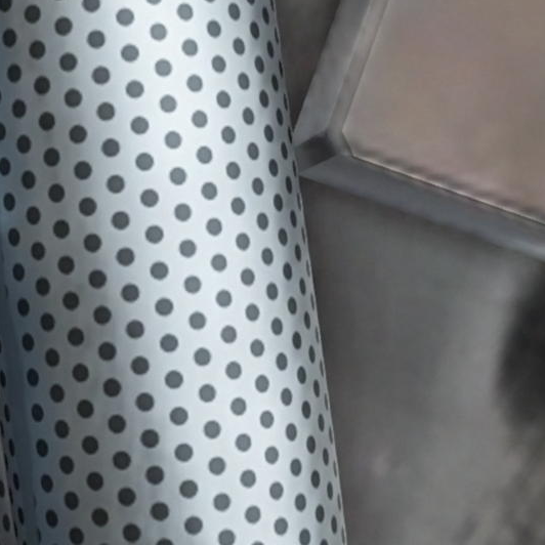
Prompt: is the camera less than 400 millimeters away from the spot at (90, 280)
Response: Yes.

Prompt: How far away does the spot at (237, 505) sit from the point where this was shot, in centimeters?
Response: Close to 20.9 centimeters.

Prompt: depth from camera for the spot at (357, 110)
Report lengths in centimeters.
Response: It's about 22.4 centimeters away.

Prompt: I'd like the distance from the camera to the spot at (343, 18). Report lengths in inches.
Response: Its depth is about 9.9 inches.

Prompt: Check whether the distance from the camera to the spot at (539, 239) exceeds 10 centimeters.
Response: Yes.

